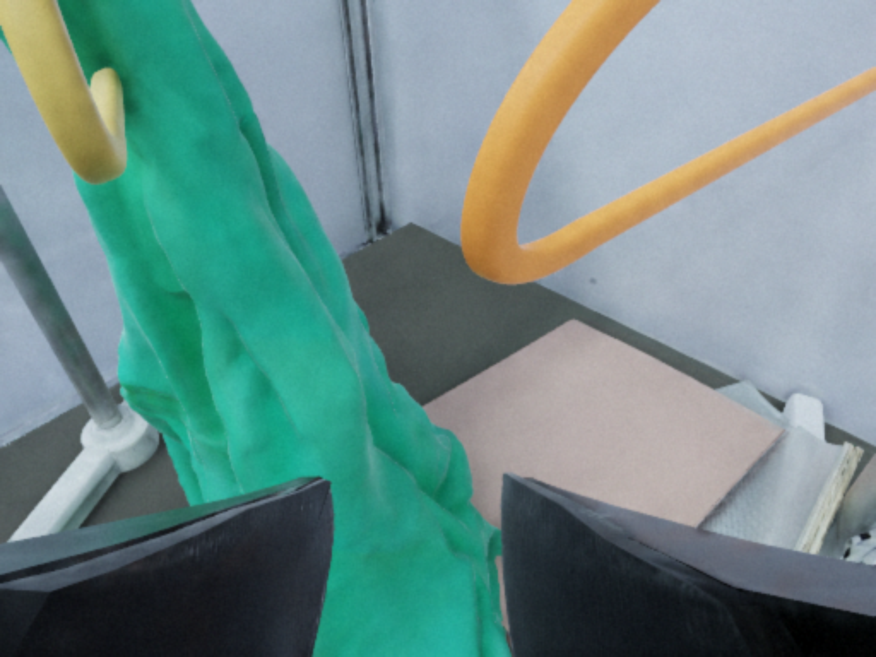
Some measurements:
To grasp the yellow hanger seen at 91,139, the jaws have to slide left.
The range from the camera to the yellow hanger seen at 91,139 is 94 mm.
The gap between the jaw tips and the orange hanger seen at 485,199 is about 47 mm.
Relative to the gripper, pixel 519,101 is on the right.
The approach-axis offset between the TCP and pixel 336,363 is 124 mm.
Ignoring sideways offset, pixel 243,283 is ahead of the fingertips along the gripper's pointing direction by 109 mm.
Horizontally, pixel 243,283 is offset from the gripper to the left.
Measured sideways from the fingers, the position of pixel 336,363 is 40 mm left.
